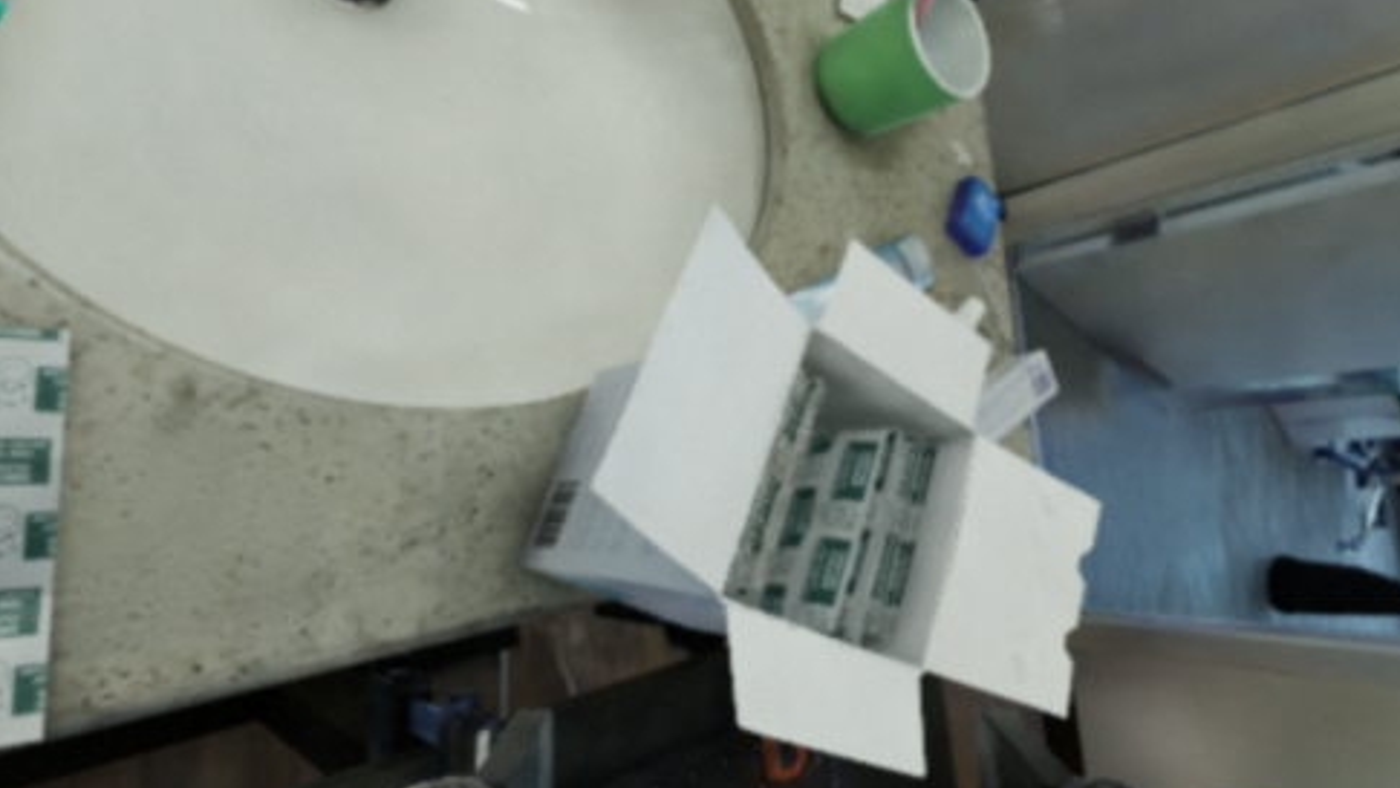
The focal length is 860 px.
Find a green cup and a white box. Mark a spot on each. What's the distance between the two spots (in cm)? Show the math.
Green cup: pixel (948, 70), depth ≈ 55.9 cm
White box: pixel (665, 445), depth ≈ 24.3 cm
Difference in the image plane ≈ 26.7 cm
Depth difference = 55.9 − 24.3 = 31.6 cm
Straight-line distance = √(difference in the image plane² + depth difference²) = √(26.7² + 31.6²) = 41.4 cm
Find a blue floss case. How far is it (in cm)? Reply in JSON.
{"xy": [977, 203], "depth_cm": 63.2}
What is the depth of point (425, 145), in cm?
52.9
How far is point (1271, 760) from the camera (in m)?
1.684
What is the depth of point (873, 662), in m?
0.308
